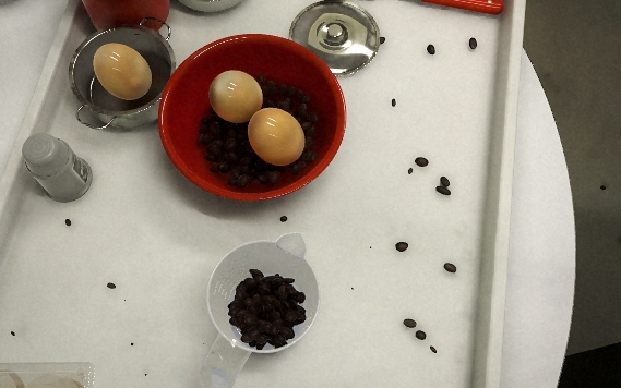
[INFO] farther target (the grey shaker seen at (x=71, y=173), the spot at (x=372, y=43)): spot at (x=372, y=43)
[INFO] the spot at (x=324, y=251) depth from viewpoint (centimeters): 54.5
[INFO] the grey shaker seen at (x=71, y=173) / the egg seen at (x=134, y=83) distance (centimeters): 9.9
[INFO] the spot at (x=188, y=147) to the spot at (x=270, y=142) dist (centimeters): 9.2
